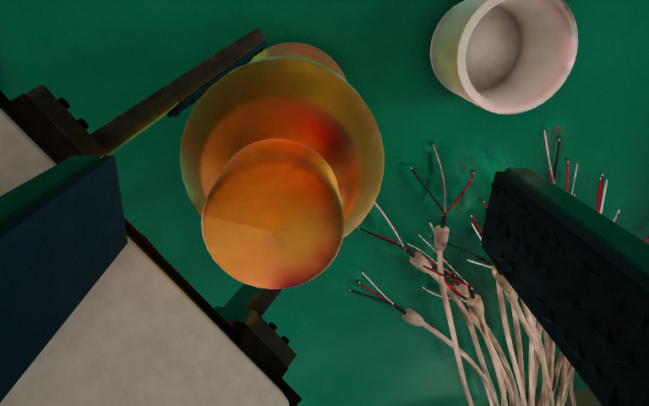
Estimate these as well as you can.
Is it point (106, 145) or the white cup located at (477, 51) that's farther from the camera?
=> The white cup located at (477, 51), by depth.
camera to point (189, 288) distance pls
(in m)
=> Roughly 0.156 m.
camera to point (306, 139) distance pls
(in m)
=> About 0.123 m.
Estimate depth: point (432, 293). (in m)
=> About 0.338 m from the camera.
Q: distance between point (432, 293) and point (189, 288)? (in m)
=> Looks like 0.227 m.
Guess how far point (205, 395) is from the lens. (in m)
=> 0.145 m, roughly.
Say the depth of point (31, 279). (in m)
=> 0.063 m or so.
